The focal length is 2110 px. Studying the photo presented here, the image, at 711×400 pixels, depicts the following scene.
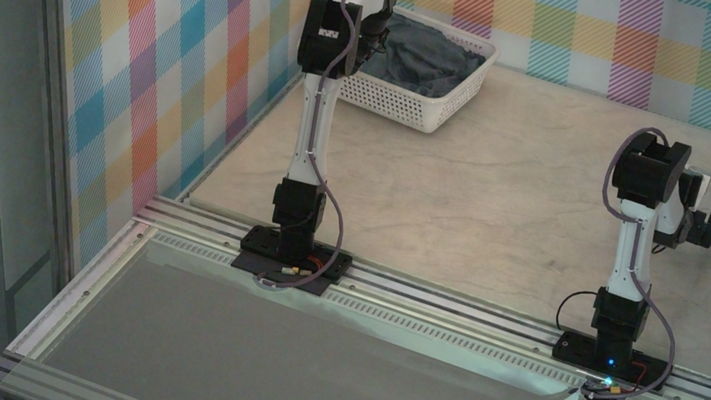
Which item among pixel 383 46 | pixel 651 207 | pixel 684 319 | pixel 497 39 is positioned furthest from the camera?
pixel 497 39

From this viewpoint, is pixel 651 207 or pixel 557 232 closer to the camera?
pixel 651 207

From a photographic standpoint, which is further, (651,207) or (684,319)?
(684,319)

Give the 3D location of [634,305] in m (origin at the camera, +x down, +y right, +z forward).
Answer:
(0.175, 0.465, 3.515)

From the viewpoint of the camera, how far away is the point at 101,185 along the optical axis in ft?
12.274

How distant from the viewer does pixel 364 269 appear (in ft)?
12.492

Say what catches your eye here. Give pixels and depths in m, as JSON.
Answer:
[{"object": "white plastic basket", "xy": [431, 105], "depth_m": 4.082}]

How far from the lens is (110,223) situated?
12.544ft

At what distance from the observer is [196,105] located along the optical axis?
400.2 centimetres

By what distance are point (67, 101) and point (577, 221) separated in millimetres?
1006

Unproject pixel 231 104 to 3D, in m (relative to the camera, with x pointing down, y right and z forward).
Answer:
(-0.188, -0.244, 4.152)

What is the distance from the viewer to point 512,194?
157.66 inches

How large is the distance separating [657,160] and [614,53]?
815 millimetres

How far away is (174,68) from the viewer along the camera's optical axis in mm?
3868

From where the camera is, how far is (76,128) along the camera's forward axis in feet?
11.776

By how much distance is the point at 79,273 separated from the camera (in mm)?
3758

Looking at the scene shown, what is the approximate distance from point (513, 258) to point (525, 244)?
0.167ft

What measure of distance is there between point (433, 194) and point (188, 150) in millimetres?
476
